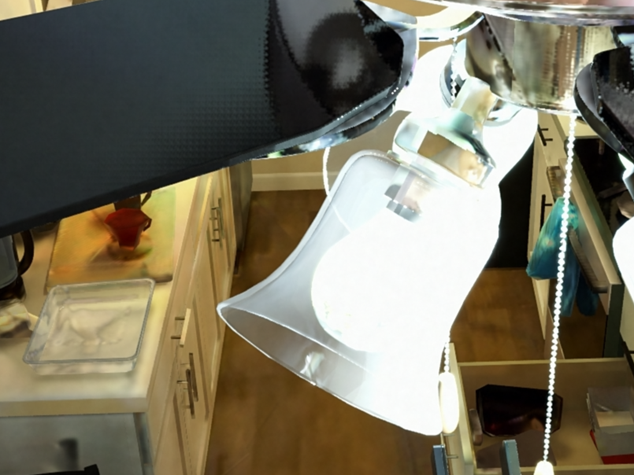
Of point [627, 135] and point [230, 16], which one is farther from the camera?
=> Point [230, 16] is deeper.
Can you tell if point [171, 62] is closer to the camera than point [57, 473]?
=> Yes
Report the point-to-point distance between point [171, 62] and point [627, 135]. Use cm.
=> It comes to 19.1 cm.
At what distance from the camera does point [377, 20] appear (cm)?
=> 46.2 cm, roughly.
